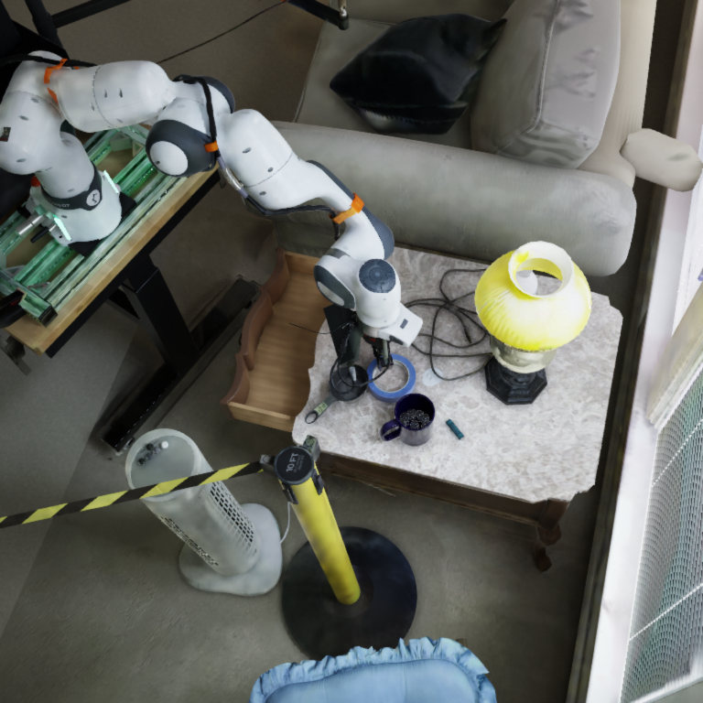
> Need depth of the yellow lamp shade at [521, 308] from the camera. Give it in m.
1.56 meters.
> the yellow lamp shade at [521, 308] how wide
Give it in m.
0.20 meters.
